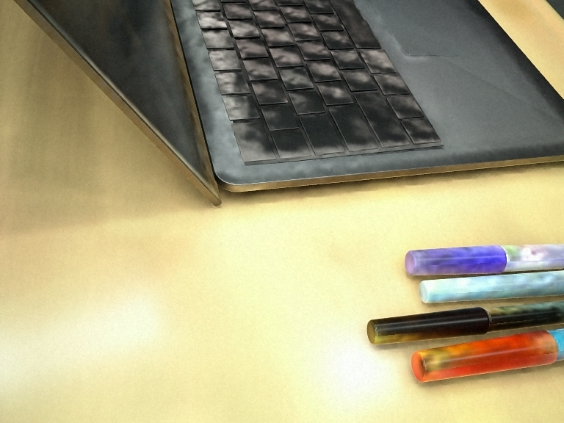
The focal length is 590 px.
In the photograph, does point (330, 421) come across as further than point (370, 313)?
No

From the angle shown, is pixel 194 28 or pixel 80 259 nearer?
pixel 80 259

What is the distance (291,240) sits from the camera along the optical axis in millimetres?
258

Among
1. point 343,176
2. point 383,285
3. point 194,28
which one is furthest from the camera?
point 194,28

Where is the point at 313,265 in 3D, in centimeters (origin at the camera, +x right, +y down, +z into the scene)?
(1.4, 2.3, 25.0)

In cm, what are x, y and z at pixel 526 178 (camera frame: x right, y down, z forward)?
(12.7, -1.7, 30.8)

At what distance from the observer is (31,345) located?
210mm

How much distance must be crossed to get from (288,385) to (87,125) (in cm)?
16.5

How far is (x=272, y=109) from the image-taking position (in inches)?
11.62

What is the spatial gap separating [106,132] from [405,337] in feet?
0.563

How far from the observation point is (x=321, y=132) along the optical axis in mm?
288

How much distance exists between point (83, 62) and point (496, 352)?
0.178 m

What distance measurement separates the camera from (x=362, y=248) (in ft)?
0.854

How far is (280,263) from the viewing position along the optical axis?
0.817 feet

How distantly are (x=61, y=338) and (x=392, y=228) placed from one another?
0.147 metres

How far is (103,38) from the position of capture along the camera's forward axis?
0.223 m

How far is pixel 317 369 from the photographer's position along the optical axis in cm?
21.8
